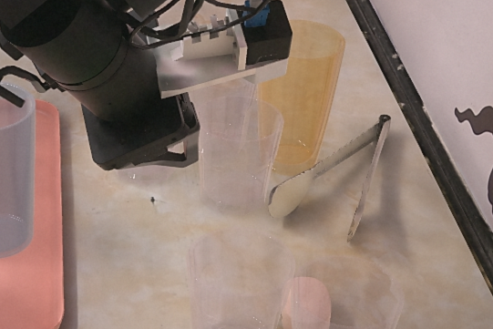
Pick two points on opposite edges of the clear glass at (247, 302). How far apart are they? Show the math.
Real size ≈ 7.3 cm
Edges: (188, 287), (282, 311)
Size in the image = √((282 - 188)² + (311 - 287)²) = 97 px
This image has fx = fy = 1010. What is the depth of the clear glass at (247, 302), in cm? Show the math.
Distance from the camera = focal length · real size / size in the image = 1010 · 7.3 / 97 = 76.0 cm
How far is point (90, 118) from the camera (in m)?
0.68
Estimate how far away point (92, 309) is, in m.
0.86
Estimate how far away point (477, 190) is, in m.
1.03
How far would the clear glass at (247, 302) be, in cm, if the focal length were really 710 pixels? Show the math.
Distance from the camera = focal length · real size / size in the image = 710 · 7.3 / 97 = 53.4 cm
